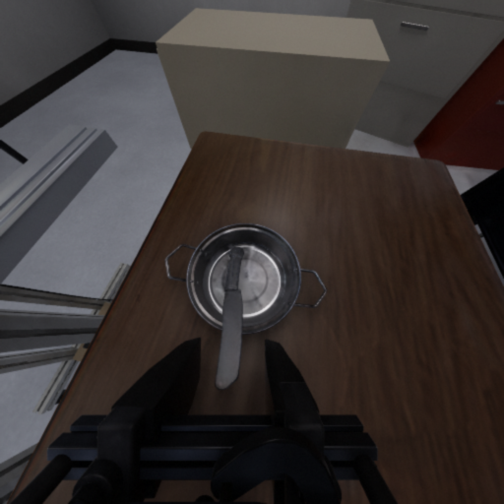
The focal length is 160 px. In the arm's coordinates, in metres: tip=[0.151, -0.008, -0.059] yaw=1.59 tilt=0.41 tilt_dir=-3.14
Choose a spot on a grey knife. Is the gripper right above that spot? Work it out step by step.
Grey knife: at (228, 330)
Going straight down, the gripper lands at: (234, 354)
Gap right in the image ≈ -0.005 m
Gap up in the image ≈ 0.015 m
Image right, in the arm's axes = (cos(yaw), sin(yaw)) = (cos(1.59), sin(1.59)) = (-0.019, 1.000)
Image up, in the arm's axes = (-sin(yaw), cos(yaw)) = (-1.000, -0.019)
Move = gap right × image right + gap up × image up = -0.005 × (-0.019, 1.000) + 0.015 × (-1.000, -0.019) = (-0.015, -0.005) m
New position = tip + move = (0.151, -0.008) + (-0.015, -0.005) = (0.136, -0.013) m
Length of the move = √((-0.015)² + (-0.005)²) = 0.016 m
Lined up (within 0.02 m)? 0.016 < 0.02, so yes
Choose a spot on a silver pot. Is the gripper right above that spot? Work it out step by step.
Silver pot: at (264, 275)
Going straight down, the gripper lands at: (234, 354)
Gap right in the image ≈ 0.025 m
Gap up in the image ≈ 0.066 m
Image right, in the arm's axes = (cos(yaw), sin(yaw)) = (cos(1.59), sin(1.59)) = (-0.019, 1.000)
Image up, in the arm's axes = (-sin(yaw), cos(yaw)) = (-1.000, -0.019)
Move = gap right × image right + gap up × image up = 0.025 × (-0.019, 1.000) + 0.066 × (-1.000, -0.019) = (-0.066, 0.024) m
New position = tip + move = (0.151, -0.008) + (-0.066, 0.024) = (0.085, 0.016) m
Length of the move = √((-0.066)² + 0.024²) = 0.070 m
Lined up (within 0.02 m)? 0.070 ≥ 0.02, so no
